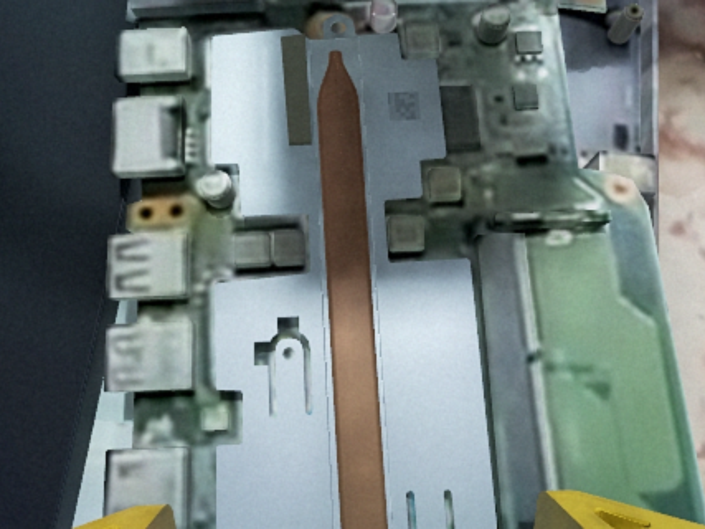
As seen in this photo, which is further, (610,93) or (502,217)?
(610,93)

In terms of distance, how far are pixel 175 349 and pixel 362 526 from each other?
0.047m

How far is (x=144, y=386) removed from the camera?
0.350ft

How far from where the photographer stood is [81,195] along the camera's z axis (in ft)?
0.400

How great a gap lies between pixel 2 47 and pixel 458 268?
0.116m

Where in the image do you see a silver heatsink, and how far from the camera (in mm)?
(298, 136), 115 mm

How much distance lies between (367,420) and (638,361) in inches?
2.10

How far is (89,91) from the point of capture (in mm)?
128

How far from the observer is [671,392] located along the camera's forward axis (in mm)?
109

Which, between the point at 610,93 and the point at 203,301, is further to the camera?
the point at 610,93

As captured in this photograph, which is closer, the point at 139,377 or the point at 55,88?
the point at 139,377

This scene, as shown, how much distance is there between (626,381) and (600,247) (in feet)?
0.086

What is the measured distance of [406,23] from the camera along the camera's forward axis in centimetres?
12.2

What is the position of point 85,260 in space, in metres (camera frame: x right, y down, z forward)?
(-0.056, -0.001, 0.118)

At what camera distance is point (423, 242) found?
0.368 ft

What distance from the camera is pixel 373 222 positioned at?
0.113 m

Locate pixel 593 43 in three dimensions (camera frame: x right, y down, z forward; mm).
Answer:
(59, -54, 141)

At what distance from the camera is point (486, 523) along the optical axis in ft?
0.328
